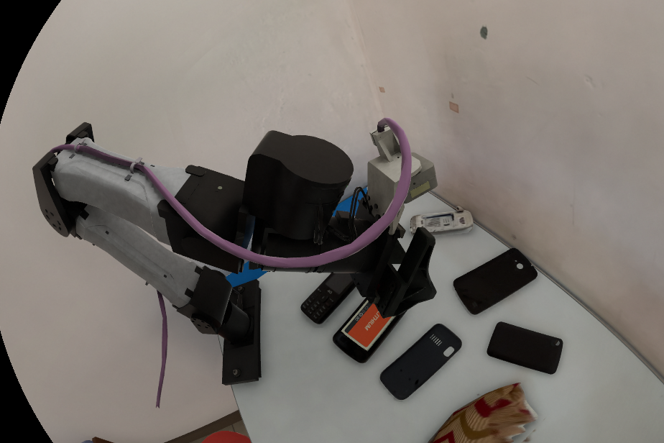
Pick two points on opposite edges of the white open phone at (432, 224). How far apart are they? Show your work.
True size ≈ 11.9 cm
Edge pixels: (409, 227), (472, 220)
Size in pixels = √((472 - 409)² + (227 - 220)²) = 63 px
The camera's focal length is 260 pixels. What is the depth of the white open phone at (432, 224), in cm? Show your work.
Distance from the camera = focal length · true size / size in pixels = 260 · 11.9 / 63 = 49.1 cm
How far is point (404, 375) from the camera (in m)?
0.31
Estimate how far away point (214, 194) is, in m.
0.20
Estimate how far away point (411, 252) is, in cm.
23.9
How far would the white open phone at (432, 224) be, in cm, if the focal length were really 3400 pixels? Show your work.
Distance from the camera = focal length · true size / size in pixels = 3400 · 11.9 / 63 = 642.2 cm
